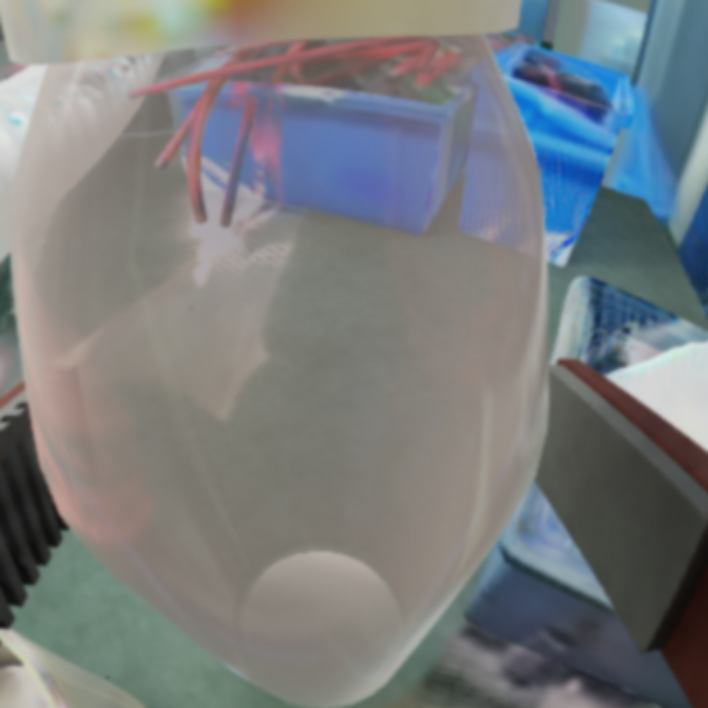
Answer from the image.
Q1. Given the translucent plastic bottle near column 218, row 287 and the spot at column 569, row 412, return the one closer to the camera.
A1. translucent plastic bottle near column 218, row 287

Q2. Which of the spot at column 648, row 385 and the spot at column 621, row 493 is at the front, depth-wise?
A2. spot at column 621, row 493

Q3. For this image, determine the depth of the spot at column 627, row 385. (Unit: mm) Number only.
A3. 104

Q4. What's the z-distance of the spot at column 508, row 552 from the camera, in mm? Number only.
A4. 93

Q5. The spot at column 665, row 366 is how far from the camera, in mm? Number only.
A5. 110

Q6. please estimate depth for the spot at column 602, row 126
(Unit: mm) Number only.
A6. 222

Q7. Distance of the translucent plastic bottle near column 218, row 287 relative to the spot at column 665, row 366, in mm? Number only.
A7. 119

